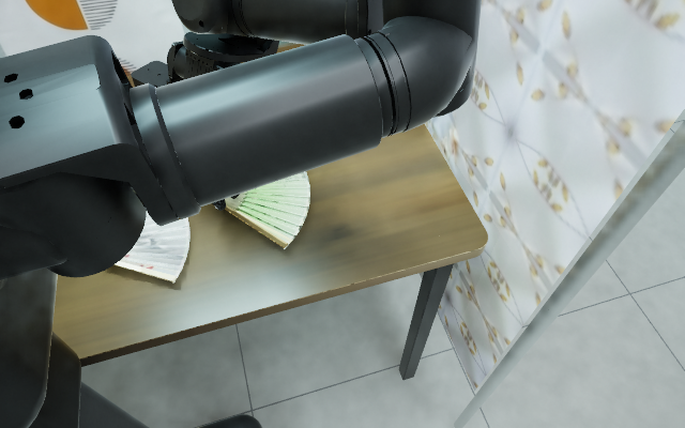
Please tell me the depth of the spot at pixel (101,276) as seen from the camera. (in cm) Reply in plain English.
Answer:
The scene depth at the spot at pixel (101,276) is 73.9 cm.
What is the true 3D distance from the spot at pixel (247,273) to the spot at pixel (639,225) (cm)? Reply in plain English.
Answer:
The straight-line distance between the spot at pixel (247,273) and the spot at pixel (639,225) is 149.5 cm.
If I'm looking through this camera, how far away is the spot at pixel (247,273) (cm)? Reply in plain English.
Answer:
Measured from the camera, the spot at pixel (247,273) is 73.9 cm away.
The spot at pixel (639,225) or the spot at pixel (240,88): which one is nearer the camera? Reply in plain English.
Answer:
Comparing the spot at pixel (639,225) with the spot at pixel (240,88), the nearer to the camera is the spot at pixel (240,88).
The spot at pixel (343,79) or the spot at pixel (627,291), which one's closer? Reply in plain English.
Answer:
Of the spot at pixel (343,79) and the spot at pixel (627,291), the one nearer the lens is the spot at pixel (343,79).
